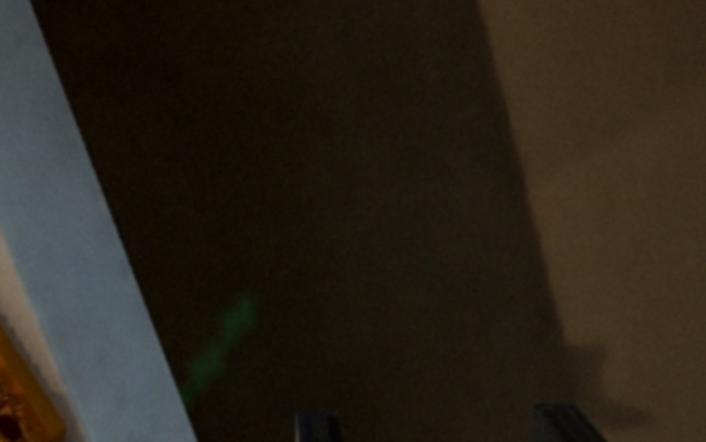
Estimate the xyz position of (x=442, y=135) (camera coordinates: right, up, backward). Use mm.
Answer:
(34, 32, -383)

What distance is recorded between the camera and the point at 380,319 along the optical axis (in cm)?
42.2

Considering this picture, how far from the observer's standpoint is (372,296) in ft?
1.379

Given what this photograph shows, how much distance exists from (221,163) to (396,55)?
0.319 feet

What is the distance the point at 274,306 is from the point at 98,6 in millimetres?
153

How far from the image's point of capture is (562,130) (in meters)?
0.362

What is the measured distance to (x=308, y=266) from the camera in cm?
43.0

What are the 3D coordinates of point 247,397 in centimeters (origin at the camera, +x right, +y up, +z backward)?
(-5.2, -8.6, -47.2)

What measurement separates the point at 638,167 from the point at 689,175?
0.017 metres

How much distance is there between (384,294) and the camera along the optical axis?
417 millimetres

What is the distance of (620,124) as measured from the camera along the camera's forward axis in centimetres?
35.2

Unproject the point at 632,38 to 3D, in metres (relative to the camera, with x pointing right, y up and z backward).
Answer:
(0.092, 0.060, -0.341)

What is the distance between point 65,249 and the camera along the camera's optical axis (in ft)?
0.830

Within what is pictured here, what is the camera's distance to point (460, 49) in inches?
14.53

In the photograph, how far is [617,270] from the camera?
0.369m

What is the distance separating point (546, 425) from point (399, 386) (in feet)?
0.899

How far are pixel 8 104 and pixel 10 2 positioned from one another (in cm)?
2.7
